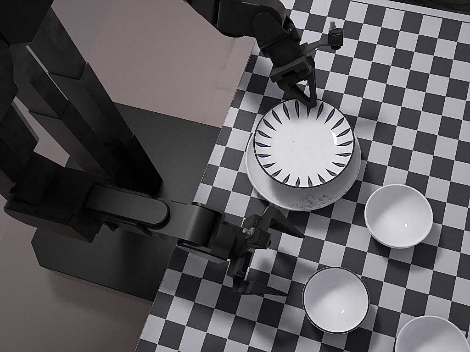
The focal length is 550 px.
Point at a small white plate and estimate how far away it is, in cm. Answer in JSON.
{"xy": [288, 129], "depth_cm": 100.5}
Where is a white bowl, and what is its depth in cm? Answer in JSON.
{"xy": [390, 220], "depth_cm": 100.5}
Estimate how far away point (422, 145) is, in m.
1.060
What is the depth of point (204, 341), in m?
0.961
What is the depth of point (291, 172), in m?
0.973
